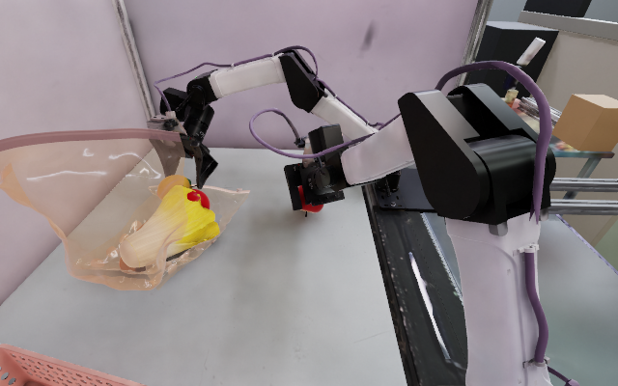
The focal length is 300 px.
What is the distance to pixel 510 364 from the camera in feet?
0.859

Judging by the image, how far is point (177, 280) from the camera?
1.930 feet

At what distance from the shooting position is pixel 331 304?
1.817 feet

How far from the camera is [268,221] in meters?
0.739

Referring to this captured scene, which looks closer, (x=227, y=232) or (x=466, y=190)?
(x=466, y=190)

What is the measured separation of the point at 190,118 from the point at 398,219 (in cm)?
58.3

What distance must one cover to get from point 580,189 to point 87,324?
125.6 cm

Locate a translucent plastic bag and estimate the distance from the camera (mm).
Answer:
(69, 181), 355 mm

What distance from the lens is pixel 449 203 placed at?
0.256 m

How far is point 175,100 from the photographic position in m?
0.734

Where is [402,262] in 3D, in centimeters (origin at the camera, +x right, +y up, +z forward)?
(20.0, -15.0, 63.8)

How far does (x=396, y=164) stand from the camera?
0.355 metres

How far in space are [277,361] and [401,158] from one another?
366mm

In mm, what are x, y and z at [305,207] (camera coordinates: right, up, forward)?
(-8, -35, 698)

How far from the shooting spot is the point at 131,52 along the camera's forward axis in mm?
918

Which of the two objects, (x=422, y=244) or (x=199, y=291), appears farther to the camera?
(x=422, y=244)

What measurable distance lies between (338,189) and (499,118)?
259mm
